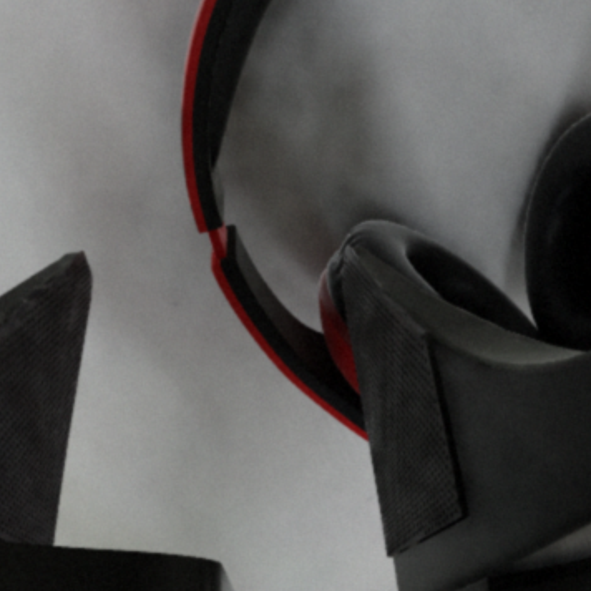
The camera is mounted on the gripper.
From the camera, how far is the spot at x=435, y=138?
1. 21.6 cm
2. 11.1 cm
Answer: 1
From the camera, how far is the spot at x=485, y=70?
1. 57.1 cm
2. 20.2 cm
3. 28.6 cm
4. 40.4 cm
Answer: 2
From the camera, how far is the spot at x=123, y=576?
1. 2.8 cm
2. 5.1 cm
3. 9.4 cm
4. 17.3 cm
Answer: 1
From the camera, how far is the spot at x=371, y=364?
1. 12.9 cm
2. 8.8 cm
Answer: 1
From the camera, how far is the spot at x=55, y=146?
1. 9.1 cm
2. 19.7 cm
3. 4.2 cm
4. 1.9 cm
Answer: 2
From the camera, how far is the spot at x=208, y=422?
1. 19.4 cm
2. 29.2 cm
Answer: 2
